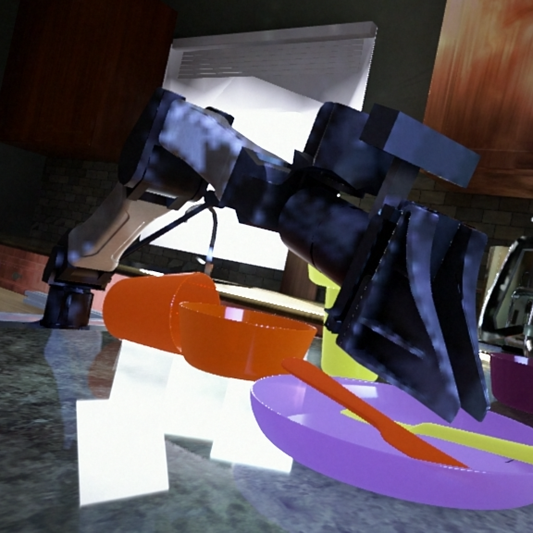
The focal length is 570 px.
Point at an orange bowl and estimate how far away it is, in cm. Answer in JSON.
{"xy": [262, 340], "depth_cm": 44.1}
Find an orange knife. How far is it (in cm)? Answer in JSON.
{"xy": [419, 452], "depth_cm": 30.9}
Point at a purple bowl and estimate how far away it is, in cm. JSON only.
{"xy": [516, 372], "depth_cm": 56.9}
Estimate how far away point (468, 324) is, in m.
0.36
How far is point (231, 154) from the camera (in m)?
0.51
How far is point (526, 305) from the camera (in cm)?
146.4
